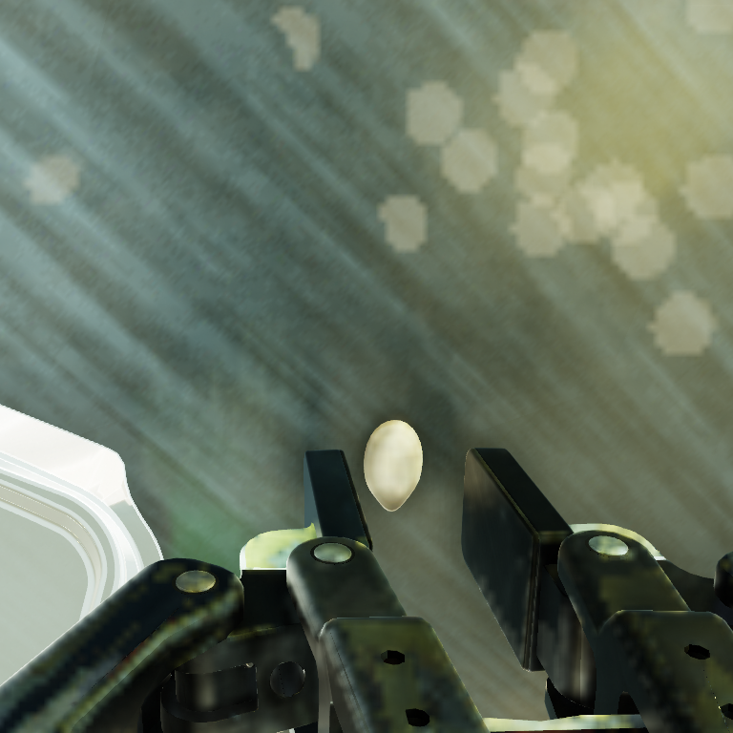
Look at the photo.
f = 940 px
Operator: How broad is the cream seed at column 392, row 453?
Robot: Around 0.4 inches, I'd say.
